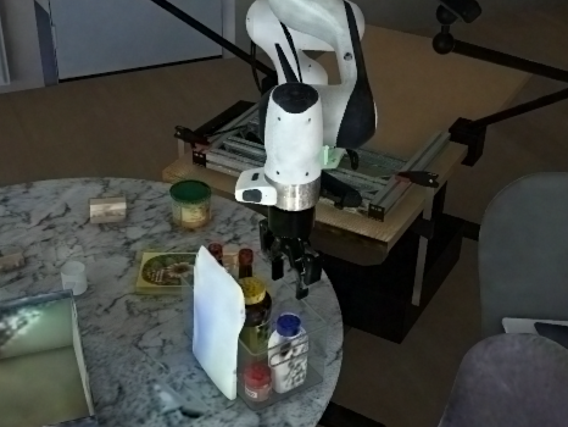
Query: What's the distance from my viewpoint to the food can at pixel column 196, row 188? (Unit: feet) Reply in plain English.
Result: Along the camera's viewing axis, the food can at pixel column 196, row 188 is 6.4 feet out.
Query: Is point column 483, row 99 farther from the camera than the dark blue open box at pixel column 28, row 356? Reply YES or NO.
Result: YES
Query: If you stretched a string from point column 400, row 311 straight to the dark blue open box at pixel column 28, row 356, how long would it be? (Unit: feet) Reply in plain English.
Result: Point column 400, row 311 and the dark blue open box at pixel column 28, row 356 sit about 4.1 feet from each other.
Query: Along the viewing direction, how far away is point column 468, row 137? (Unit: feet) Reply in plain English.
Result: Seen from the camera, point column 468, row 137 lies at a depth of 7.6 feet.
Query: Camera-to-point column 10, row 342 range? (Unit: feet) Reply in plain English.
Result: The depth of point column 10, row 342 is 5.1 feet.
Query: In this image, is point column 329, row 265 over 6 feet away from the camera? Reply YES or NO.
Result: YES
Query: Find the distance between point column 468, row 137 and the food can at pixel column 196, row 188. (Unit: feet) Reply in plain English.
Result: The real-world distance between point column 468, row 137 and the food can at pixel column 196, row 188 is approximately 2.5 feet.
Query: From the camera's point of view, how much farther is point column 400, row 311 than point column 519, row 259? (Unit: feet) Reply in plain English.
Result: Relative to point column 519, row 259, point column 400, row 311 is further back by 1.4 feet.
